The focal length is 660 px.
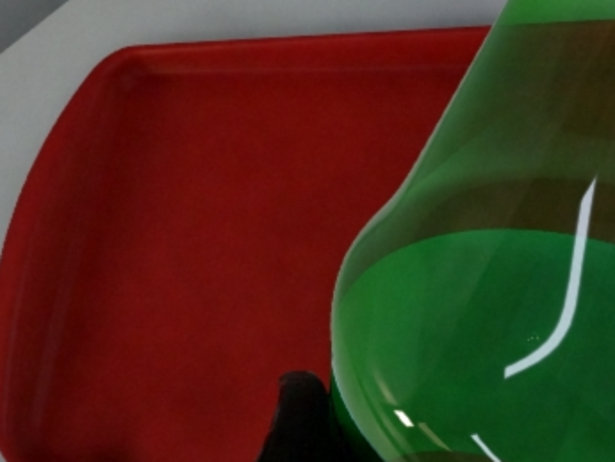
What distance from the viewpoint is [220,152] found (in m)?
0.368

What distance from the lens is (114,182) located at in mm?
391

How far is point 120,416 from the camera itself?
345 millimetres

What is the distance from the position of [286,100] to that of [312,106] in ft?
0.054

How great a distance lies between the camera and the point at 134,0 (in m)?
0.431

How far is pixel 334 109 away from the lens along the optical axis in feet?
1.141

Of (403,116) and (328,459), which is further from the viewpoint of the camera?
(403,116)

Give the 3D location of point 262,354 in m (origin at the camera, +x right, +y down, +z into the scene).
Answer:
(-0.022, 0.061, 0.325)

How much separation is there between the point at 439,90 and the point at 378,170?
0.046 metres

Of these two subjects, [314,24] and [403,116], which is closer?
[403,116]

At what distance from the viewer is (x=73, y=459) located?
34.9 cm

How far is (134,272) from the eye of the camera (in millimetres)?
368

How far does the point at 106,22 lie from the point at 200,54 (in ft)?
0.333

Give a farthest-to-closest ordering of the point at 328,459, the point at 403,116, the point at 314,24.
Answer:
1. the point at 314,24
2. the point at 403,116
3. the point at 328,459

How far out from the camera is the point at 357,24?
0.360 m

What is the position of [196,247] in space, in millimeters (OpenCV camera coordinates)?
(-60, 9, 356)

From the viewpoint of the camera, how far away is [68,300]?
0.378 metres

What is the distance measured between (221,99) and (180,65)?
1.45 inches

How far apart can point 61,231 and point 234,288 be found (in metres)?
0.122

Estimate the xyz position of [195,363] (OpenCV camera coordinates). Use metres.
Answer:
(-0.058, 0.069, 0.337)

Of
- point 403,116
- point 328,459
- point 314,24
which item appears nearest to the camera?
point 328,459
